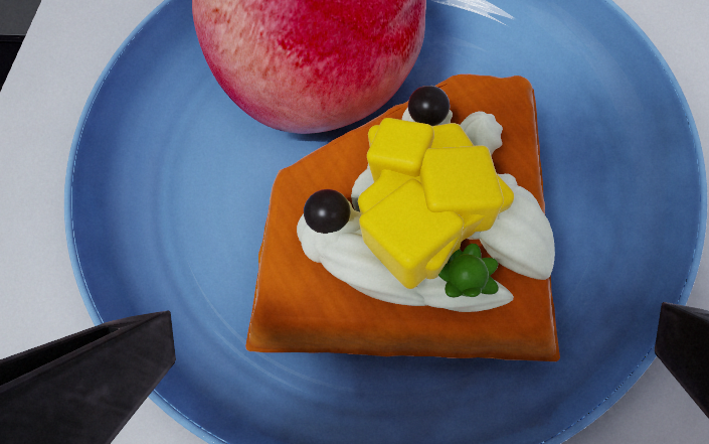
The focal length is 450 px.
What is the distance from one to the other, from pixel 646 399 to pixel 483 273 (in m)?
0.081

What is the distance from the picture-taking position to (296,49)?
4.87 inches

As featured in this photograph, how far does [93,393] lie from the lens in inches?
2.70

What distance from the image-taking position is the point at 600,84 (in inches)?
6.47

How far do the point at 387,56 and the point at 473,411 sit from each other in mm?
106

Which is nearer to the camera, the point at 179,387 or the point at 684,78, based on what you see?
the point at 179,387

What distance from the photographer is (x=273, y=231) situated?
125 millimetres

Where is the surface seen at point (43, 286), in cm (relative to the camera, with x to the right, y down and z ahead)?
(-10.5, 2.2, 16.8)

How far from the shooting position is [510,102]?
13.2cm

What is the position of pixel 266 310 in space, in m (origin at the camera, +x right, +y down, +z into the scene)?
(-0.021, 0.022, 0.116)

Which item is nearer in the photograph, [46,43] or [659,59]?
[659,59]

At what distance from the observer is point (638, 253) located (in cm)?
13.7

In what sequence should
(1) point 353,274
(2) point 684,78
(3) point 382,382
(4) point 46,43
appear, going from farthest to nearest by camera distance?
(4) point 46,43, (2) point 684,78, (3) point 382,382, (1) point 353,274

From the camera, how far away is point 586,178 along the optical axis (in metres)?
0.158

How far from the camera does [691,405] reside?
131 millimetres

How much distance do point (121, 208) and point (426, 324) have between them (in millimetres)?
110

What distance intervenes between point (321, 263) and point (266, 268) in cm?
1.5
